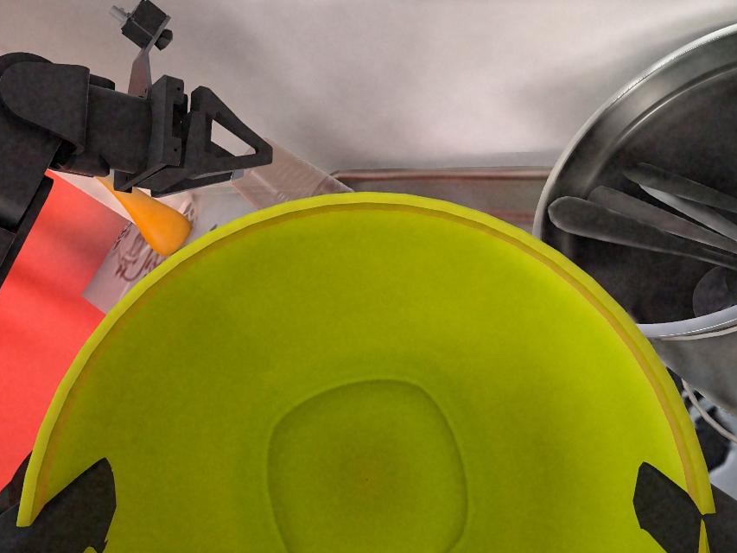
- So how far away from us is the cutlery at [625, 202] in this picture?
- 0.351 meters.
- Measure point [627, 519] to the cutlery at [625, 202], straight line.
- 0.279 meters.
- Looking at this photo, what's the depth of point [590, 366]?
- 0.100 meters.
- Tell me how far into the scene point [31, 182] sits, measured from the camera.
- 0.437 meters.
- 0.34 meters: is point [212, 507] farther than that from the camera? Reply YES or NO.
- NO.
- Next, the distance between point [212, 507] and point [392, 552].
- 0.072 meters.
